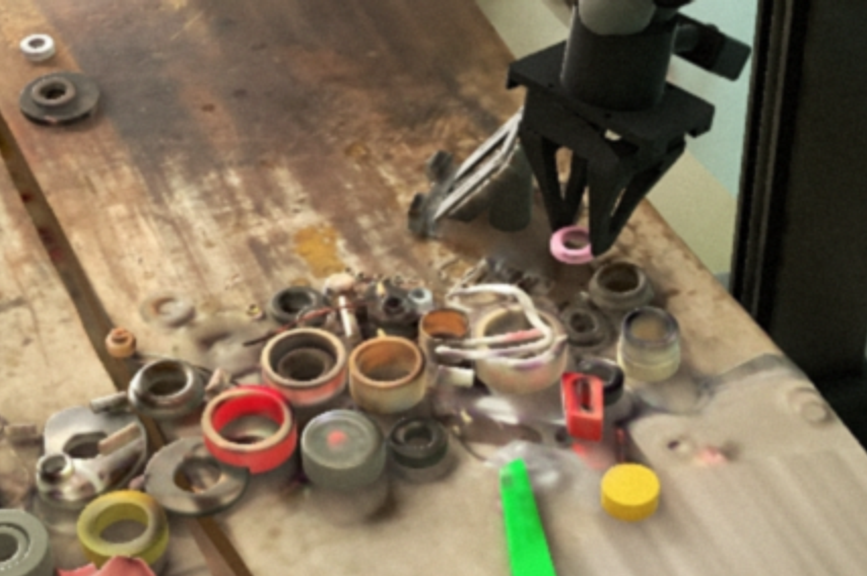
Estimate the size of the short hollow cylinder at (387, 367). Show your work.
Physical span: about 4.6 cm
Edge pixels: (387, 336), (387, 413)
Span in the image = 413 - 336 = 77 px
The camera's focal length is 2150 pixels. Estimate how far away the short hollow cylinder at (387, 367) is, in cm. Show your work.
Distance from the camera = focal length * physical span / span in the image = 2150 * 4.6 / 77 = 128.4 cm
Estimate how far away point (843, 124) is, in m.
1.857
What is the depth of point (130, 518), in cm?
117.6
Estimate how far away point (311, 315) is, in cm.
127.0
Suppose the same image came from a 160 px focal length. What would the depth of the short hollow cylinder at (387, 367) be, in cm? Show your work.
Distance from the camera = focal length * physical span / span in the image = 160 * 4.6 / 77 = 9.6 cm
